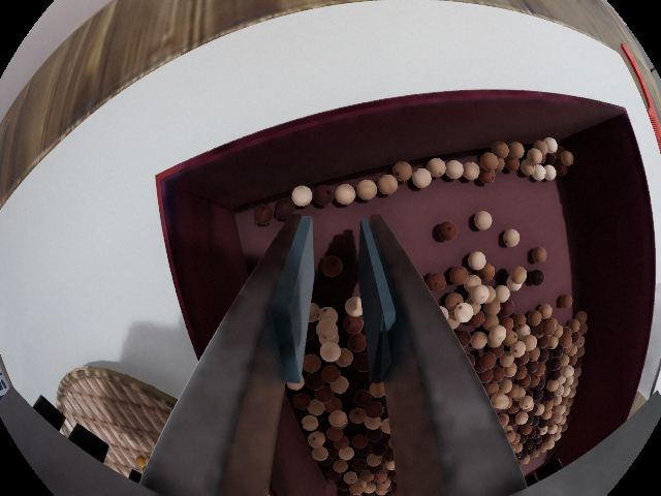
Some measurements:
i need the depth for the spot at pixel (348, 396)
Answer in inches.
4.0 inches, roughly.
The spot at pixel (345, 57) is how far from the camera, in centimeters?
Somewhere near 9.8 centimeters.
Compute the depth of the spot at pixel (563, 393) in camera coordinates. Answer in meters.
I'd say 0.095 meters.
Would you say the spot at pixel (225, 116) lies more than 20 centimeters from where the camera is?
no
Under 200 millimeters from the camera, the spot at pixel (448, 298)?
yes
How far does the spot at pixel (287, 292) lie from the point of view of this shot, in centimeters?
4.2 centimeters or so.
